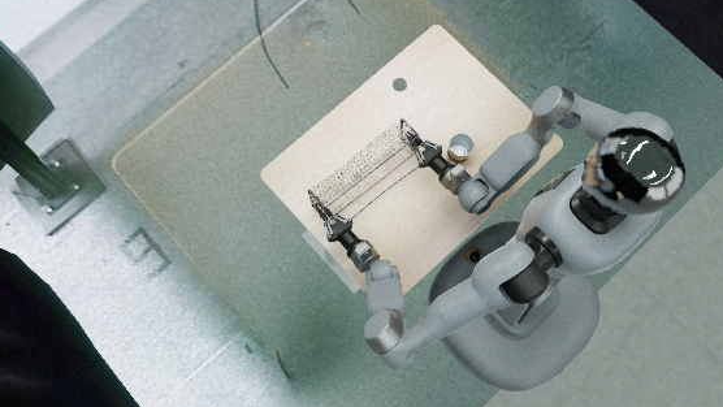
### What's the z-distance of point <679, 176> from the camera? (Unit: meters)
1.29

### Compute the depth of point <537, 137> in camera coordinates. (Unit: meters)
2.00

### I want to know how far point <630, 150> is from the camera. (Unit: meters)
1.30

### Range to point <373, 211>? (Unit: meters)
2.26

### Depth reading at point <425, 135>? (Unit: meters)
2.33

